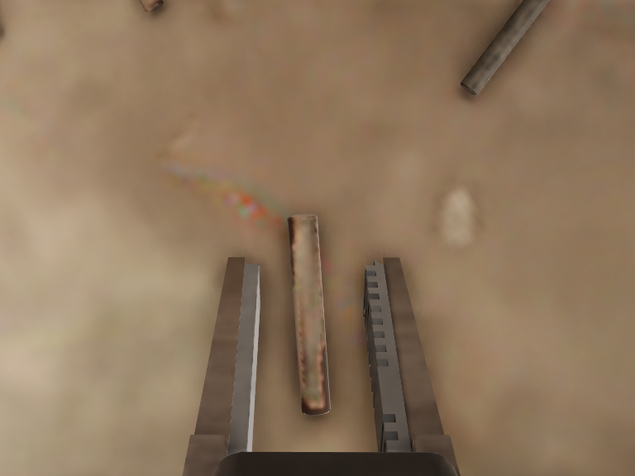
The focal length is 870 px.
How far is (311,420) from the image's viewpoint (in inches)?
7.72

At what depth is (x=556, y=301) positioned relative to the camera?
19.3 cm

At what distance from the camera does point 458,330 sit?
194 mm

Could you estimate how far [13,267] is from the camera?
0.622ft

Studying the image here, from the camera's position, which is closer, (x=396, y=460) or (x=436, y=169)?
(x=396, y=460)

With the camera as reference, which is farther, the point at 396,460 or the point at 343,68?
the point at 343,68

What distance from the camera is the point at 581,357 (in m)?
0.195

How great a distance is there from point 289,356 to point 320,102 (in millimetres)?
56

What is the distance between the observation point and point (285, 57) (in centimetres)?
18.5

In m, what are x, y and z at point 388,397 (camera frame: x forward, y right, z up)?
(0.150, 0.012, -0.027)

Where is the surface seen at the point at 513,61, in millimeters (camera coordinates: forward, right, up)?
(186, 41, 37)

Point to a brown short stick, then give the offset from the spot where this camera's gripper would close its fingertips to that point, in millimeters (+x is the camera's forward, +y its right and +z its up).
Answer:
(307, 307), offset (-3, -1, -5)

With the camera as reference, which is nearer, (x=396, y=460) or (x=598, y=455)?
(x=396, y=460)

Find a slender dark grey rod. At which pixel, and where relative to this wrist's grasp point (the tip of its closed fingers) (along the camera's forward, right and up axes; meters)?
(475, 84), offset (-0.006, 0.033, 0.042)

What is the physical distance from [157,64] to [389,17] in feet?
0.164

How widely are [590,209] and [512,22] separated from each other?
0.044 metres

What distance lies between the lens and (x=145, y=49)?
184mm

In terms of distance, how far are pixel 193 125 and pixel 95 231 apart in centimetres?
3.2

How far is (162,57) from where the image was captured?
18.4 centimetres
